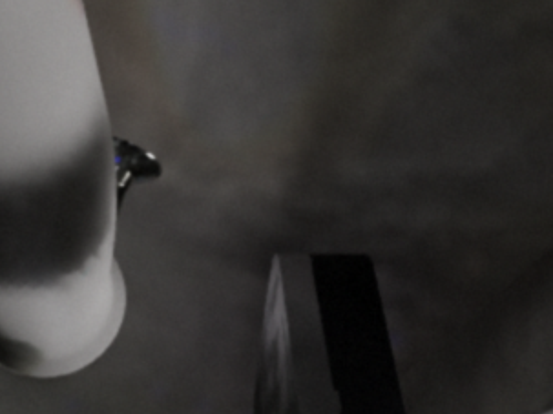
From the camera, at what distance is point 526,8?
9.8 cm

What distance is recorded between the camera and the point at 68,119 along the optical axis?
0.234ft

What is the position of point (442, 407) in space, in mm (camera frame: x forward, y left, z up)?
(199, -28, -34)

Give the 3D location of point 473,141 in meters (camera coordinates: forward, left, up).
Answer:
(0.125, -0.021, 0.007)

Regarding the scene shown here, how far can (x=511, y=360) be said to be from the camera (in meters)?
0.161

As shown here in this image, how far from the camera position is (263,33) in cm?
11.4

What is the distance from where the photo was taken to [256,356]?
0.839 ft

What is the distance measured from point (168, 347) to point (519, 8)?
18.9 centimetres

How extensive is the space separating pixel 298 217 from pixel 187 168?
1.8 centimetres

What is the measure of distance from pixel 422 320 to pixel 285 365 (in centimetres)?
11.7

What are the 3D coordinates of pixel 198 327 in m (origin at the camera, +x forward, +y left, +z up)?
(0.246, 0.017, -0.026)

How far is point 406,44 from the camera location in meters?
0.109

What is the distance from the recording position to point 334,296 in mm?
79

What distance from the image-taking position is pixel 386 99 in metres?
0.121

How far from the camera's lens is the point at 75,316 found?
114mm
